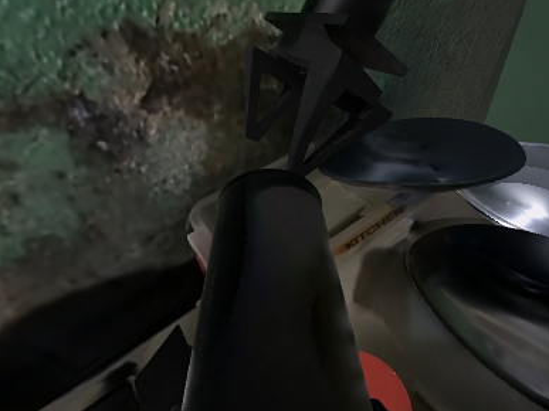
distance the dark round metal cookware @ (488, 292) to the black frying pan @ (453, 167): 14.6 cm.
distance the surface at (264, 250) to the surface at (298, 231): 1.9 cm.
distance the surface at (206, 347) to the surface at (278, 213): 6.1 cm.
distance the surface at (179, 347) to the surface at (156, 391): 3.5 cm.
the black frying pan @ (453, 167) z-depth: 34.7 cm.
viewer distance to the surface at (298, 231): 12.2 cm.
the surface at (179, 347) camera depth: 22.3 cm.
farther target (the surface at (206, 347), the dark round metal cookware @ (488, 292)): The dark round metal cookware @ (488, 292).
